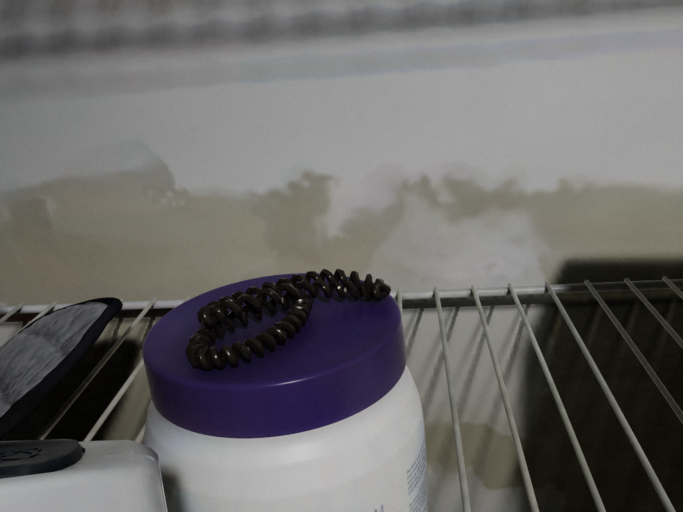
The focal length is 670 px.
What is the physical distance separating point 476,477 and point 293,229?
0.257 metres

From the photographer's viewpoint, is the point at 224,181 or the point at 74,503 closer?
the point at 74,503

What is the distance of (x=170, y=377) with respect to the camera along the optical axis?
204 mm

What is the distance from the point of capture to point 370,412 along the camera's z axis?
0.212 meters

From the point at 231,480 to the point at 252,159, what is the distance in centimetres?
30.5

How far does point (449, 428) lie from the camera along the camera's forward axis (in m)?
0.540

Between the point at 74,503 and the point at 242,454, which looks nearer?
the point at 74,503

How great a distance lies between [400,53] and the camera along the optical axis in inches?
17.35

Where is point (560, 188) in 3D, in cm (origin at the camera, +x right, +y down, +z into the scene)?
(15.0, -4.6, 46.5)

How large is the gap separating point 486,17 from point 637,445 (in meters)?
0.274

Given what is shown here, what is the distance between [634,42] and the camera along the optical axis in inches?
16.85

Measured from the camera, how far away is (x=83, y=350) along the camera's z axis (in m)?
0.322

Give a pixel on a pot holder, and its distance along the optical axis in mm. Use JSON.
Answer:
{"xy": [52, 346], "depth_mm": 344}

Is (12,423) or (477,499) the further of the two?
(477,499)

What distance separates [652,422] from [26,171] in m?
0.508

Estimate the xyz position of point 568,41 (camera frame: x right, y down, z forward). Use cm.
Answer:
(14.5, -13.7, 43.1)

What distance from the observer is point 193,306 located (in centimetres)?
25.4

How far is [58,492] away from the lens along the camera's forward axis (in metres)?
0.093
